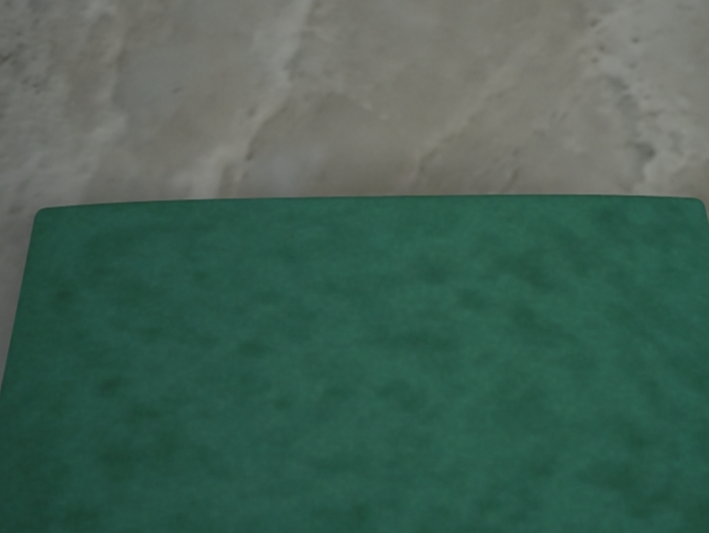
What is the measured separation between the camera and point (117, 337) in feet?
0.357

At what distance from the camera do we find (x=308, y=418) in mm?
103

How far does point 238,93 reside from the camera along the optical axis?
0.176 meters

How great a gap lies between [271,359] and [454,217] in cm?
2.4

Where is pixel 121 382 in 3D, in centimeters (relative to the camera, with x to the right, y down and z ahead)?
(-2.2, 1.1, 10.6)

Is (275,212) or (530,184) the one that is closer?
(275,212)

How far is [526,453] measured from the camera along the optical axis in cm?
10.1

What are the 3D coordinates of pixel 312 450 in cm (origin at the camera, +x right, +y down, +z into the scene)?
(-0.4, 1.6, 10.2)

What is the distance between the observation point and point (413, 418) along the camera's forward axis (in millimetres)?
103

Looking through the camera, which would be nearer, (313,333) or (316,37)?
(313,333)

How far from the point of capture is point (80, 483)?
101 millimetres

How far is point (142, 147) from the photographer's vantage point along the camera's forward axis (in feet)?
0.566

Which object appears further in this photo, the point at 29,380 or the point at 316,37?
the point at 316,37

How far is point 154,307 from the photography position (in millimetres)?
110

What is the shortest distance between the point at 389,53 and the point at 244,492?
9.7cm

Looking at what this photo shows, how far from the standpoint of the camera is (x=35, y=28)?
181 mm

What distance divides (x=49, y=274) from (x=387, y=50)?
83 mm

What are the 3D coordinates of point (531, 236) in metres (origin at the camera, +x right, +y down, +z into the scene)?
(0.018, -0.003, 0.113)

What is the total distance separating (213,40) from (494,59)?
0.145ft
